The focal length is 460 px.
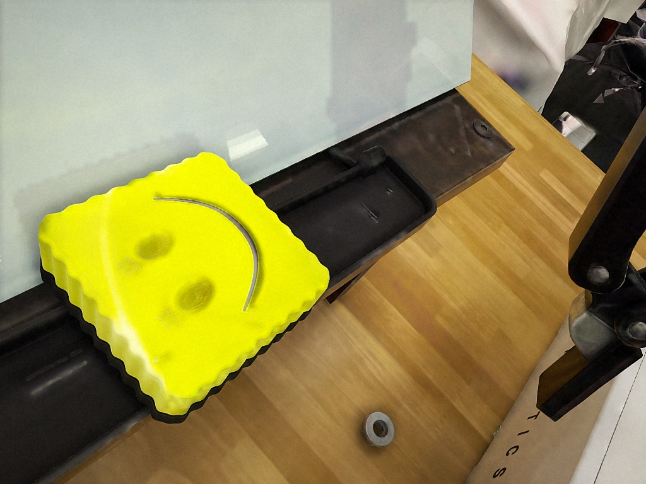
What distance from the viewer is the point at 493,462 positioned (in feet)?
1.127

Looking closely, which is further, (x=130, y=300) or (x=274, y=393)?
(x=274, y=393)

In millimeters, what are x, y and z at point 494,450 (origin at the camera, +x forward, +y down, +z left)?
(360, 165, -135)

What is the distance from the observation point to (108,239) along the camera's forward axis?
0.328 feet

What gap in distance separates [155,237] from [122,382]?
0.116 feet

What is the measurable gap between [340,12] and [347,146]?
5.3cm

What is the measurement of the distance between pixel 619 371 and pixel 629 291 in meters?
0.025

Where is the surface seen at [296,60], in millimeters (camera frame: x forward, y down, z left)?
(159, -63, 9)

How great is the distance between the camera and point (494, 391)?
16.08 inches

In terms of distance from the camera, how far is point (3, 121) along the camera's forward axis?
0.322ft

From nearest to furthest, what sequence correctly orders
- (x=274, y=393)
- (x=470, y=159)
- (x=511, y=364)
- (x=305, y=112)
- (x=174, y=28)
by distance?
(x=174, y=28)
(x=305, y=112)
(x=470, y=159)
(x=274, y=393)
(x=511, y=364)

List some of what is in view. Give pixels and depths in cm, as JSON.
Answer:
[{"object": "yellow block", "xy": [212, 307], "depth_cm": 10.1}, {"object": "gray nut", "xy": [383, 426], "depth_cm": 34.2}]

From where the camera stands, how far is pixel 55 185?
0.109 meters

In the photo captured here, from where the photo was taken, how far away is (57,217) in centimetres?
9.8

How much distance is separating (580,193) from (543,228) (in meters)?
0.134

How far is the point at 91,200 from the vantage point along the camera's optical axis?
10.4 centimetres

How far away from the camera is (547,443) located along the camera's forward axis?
0.306 meters

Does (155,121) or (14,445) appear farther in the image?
(155,121)
